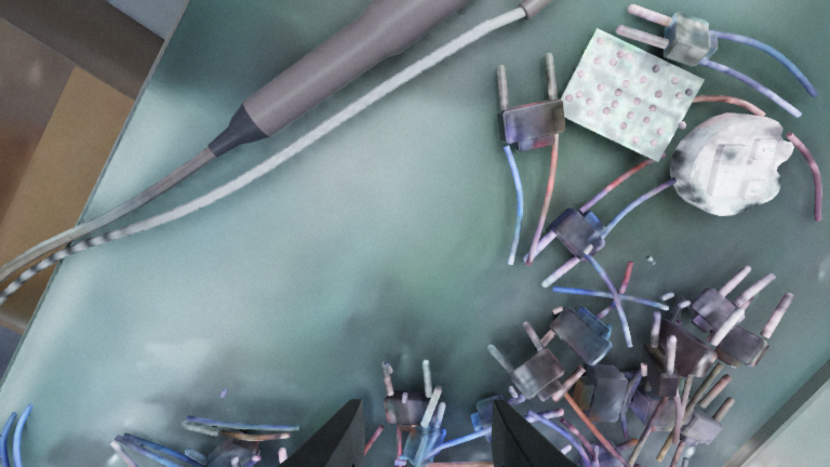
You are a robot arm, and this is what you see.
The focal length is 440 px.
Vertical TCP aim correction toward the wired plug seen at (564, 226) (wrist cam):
Up.
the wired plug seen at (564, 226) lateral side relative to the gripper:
Right.
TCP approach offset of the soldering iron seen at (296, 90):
0.07 m.
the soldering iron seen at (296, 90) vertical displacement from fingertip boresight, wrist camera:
Up 0.08 m.
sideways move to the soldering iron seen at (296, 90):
Left 0.04 m.
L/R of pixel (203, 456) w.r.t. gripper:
Left.
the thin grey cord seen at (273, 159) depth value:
0.16 m.
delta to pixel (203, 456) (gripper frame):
Left 0.10 m, down 0.08 m, forward 0.07 m.
